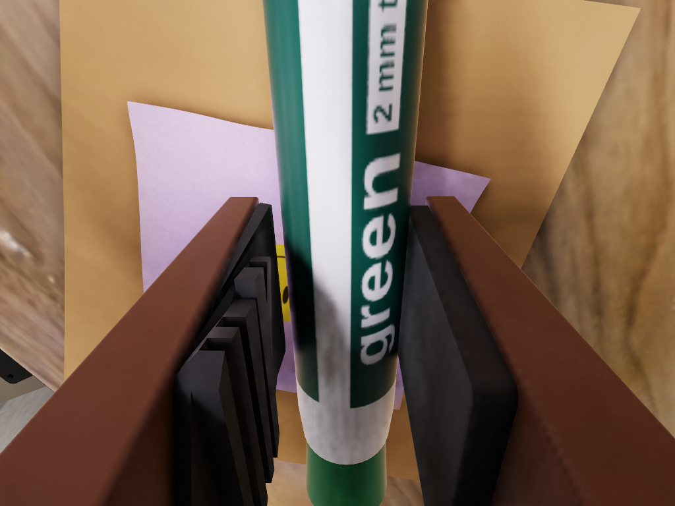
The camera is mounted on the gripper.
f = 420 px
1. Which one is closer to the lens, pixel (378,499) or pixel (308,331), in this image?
Pixel (308,331).
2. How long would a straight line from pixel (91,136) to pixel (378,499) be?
Approx. 10.1 cm.
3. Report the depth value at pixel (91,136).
Approx. 9.4 cm.
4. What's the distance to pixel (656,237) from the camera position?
Approx. 11.5 cm.
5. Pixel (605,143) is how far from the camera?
Approx. 10.1 cm.
